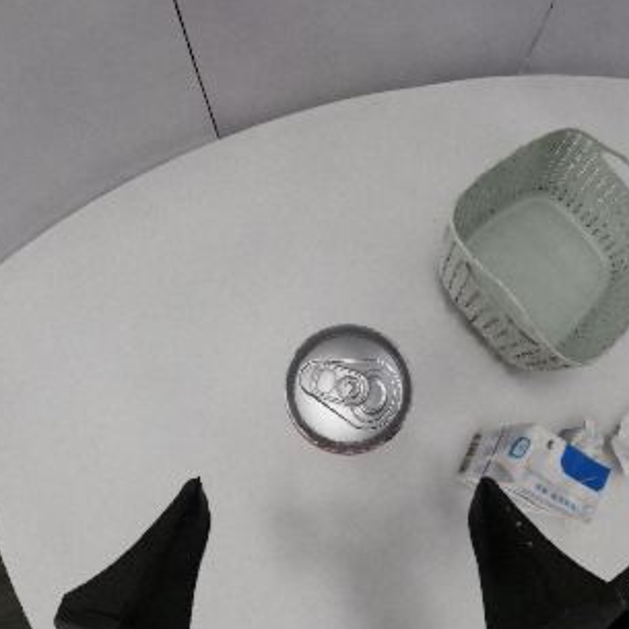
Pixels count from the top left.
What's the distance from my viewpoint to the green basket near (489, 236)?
Around 13 inches
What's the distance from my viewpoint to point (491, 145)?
Around 15 inches
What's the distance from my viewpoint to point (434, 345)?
Around 12 inches
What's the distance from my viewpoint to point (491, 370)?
Around 12 inches
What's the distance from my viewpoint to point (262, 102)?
Around 15 inches
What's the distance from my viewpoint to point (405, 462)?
Around 11 inches
